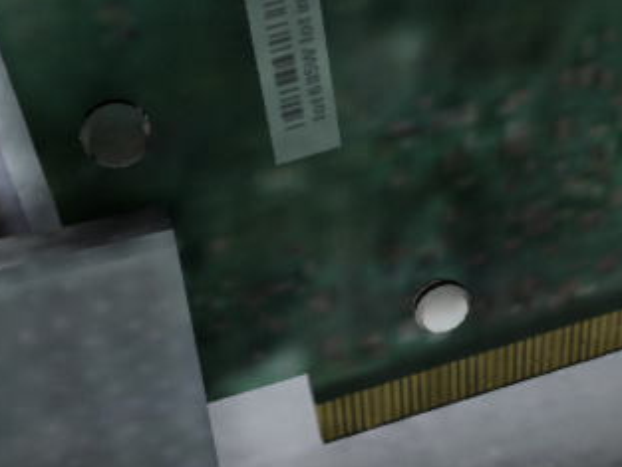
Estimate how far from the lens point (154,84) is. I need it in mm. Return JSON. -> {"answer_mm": 88}
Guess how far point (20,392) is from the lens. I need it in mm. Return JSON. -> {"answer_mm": 99}
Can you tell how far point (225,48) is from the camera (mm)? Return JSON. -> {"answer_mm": 88}
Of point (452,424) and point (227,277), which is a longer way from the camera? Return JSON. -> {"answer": "point (452,424)"}
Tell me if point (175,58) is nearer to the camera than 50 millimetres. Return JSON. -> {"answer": false}
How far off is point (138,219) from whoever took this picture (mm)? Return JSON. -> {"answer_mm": 94}
